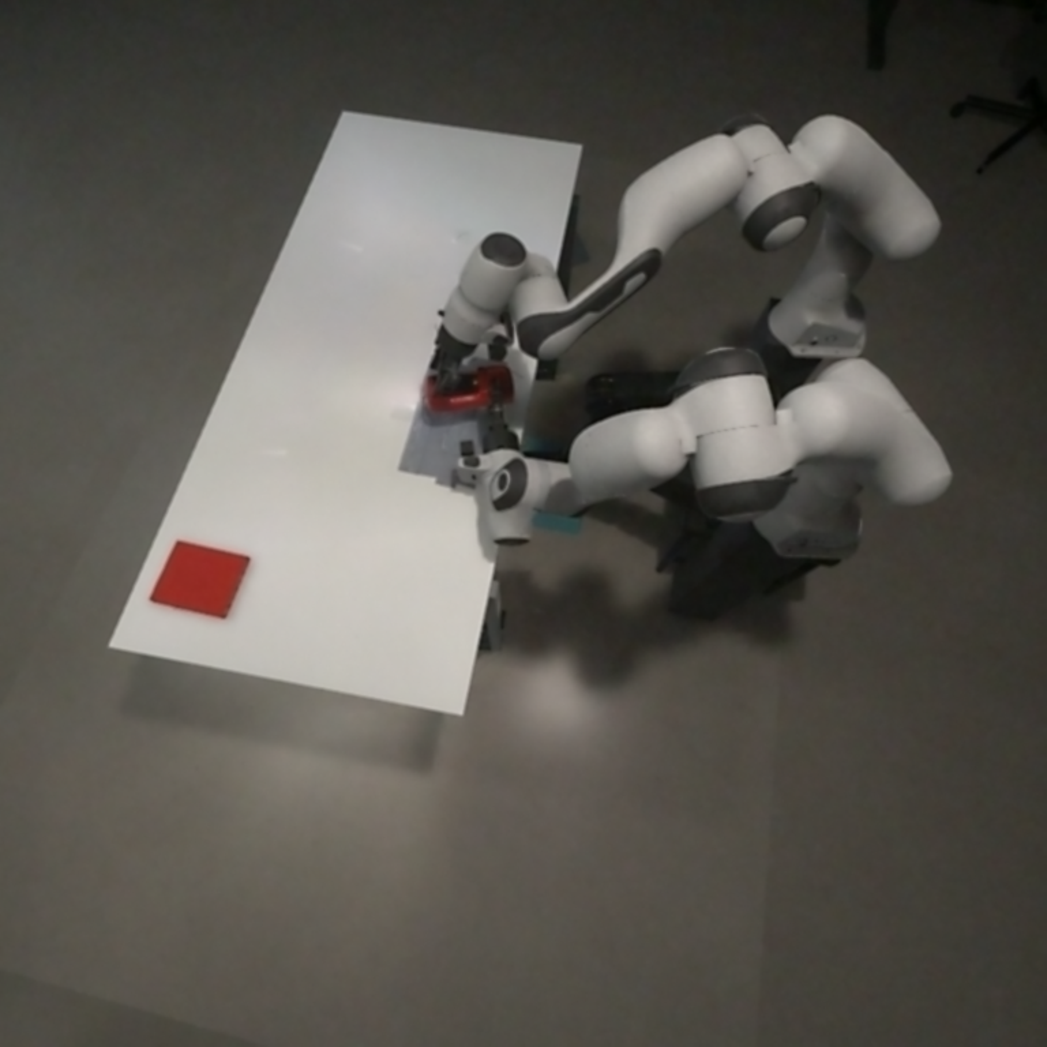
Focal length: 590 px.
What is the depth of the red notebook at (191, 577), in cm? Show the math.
Physical span ≈ 15.6 cm
Edge pixels: (162, 570), (238, 588)
Apparent span = sqrt((238 - 162)^2 + (588 - 570)^2) = 78 px
Distance from the camera = focal length * physical span / apparent span = 590 * 15.6 / 78 = 118.0 cm
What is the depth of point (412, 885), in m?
1.552
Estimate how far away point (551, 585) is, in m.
1.854
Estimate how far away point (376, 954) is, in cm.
149.5
